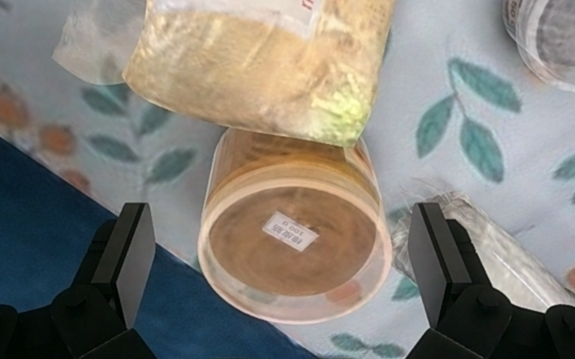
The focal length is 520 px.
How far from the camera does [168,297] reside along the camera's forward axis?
13.10 inches

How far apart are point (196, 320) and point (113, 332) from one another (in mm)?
233

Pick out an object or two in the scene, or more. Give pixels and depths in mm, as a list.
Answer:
- snack pouch (282, 7): 162 mm

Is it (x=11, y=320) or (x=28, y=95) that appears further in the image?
(x=28, y=95)

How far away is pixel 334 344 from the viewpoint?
0.35m

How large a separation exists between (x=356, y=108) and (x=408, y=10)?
6.6 centimetres

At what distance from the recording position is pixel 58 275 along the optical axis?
32.0 centimetres

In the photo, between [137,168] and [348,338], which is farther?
[348,338]

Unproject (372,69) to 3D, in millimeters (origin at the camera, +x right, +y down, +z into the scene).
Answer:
(33, -42, 195)

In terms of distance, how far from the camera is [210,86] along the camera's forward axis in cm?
17.6

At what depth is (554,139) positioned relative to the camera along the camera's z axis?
268 mm

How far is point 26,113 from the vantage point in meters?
0.26

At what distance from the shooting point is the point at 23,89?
247mm

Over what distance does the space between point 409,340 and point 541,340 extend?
0.24m

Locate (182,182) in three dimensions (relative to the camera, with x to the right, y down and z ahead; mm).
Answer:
(-57, 1, 280)

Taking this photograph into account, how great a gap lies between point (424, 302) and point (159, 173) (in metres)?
0.17

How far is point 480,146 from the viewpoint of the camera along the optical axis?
26.9cm

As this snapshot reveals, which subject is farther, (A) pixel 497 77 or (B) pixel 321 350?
(B) pixel 321 350
